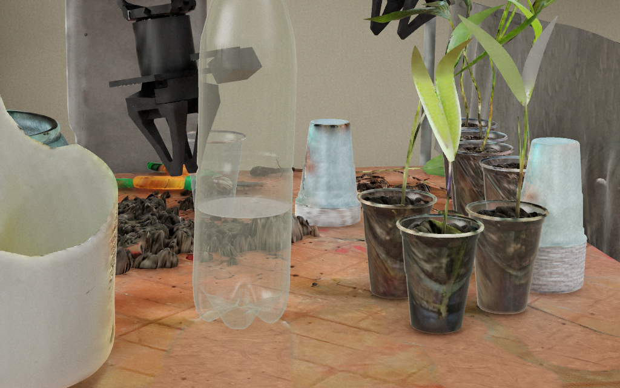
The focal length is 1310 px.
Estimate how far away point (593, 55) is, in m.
1.747
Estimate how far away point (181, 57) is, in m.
1.274
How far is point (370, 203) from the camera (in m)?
1.164
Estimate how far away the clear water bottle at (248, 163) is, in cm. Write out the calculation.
Real size: about 7.9 cm
Endpoints: (196, 162), (292, 165)
Size in pixels = sqrt((292 - 196)^2 + (165 - 162)^2) = 96 px
Distance from the camera = focal length * real size / size in pixels = 1310 * 7.9 / 96 = 107.8 cm
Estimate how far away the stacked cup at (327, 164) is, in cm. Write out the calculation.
Real size: about 10.1 cm
Endpoints: (327, 118), (327, 209)
Size in pixels = 209 - 118 = 91 px
Distance from the camera = focal length * real size / size in pixels = 1310 * 10.1 / 91 = 145.4 cm
